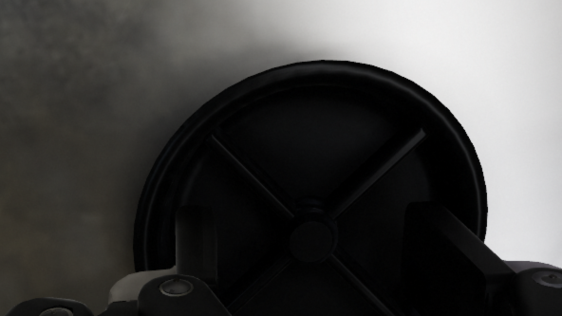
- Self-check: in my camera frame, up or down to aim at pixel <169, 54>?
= up
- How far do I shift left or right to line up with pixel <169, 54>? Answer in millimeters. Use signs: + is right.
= -30
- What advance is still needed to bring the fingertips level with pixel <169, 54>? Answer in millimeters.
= 28
